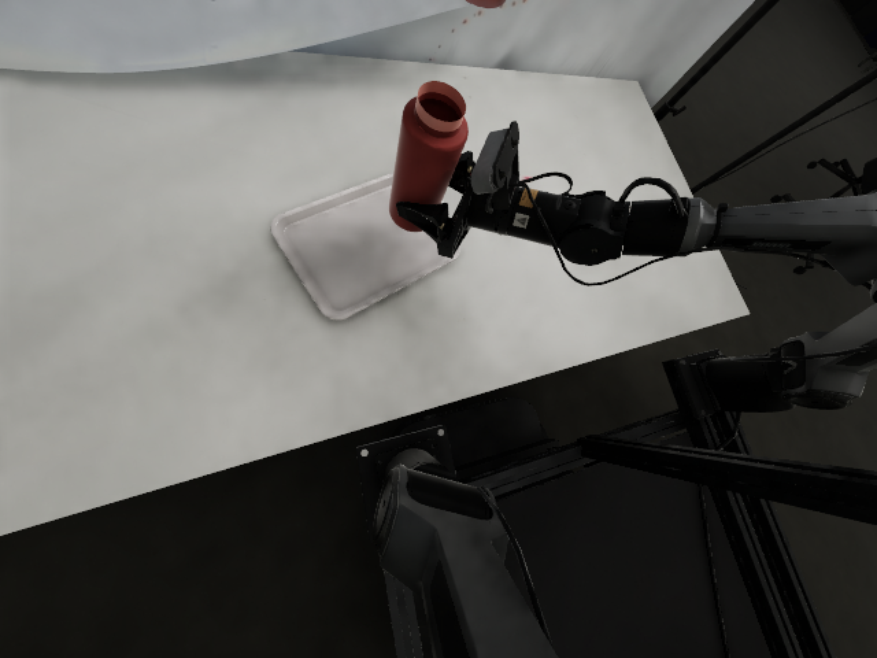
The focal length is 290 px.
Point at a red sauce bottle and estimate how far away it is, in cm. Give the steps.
Position in the image: (417, 178)
Endpoints: (396, 152), (457, 161)
Size in the image = √((457 − 396)² + (161 − 152)²) = 62 px
Physical size ≈ 6.7 cm
Distance from the camera = focal length × physical size ÷ size in the image = 290 × 6.7 ÷ 62 = 31.3 cm
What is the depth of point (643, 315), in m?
0.591
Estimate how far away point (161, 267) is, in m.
0.394
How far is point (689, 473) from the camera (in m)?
0.329
